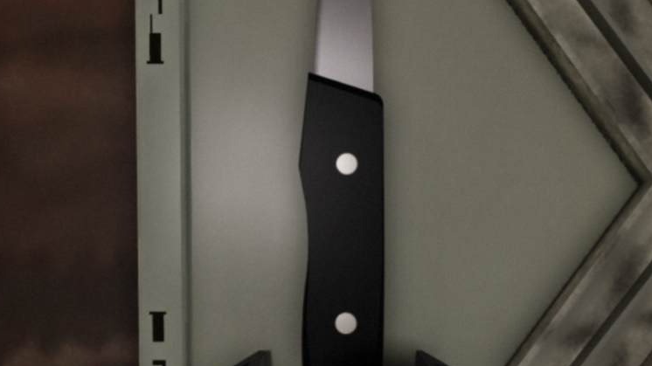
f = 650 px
Question: relative position of the black handled knife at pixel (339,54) wrt fingertips in gripper coords
Tell me briefly.
Answer: Go 0.0cm left, 7.2cm up and 3.4cm forward.

Question: how much do i slide the jaws over and up or down so they're lined up on the spot at pixel (439,109)
Tell me briefly.
Answer: Slide 2.8cm right and 5.7cm up.

Question: Work out how far the gripper fingertips are from the spot at pixel (609,258). Tell me briefly.
Answer: Approximately 7.8cm.

Question: In the wrist view, how should the gripper be shifted to sit in line with the spot at pixel (377,198)? Tell me briefly.
Answer: Approximately 0.9cm right and 3.9cm up.

Question: how far forward along the approach axis is the spot at pixel (377,198) relative to the finger tips
Tell me briefly.
Answer: Roughly 1.4cm ahead of the tips.

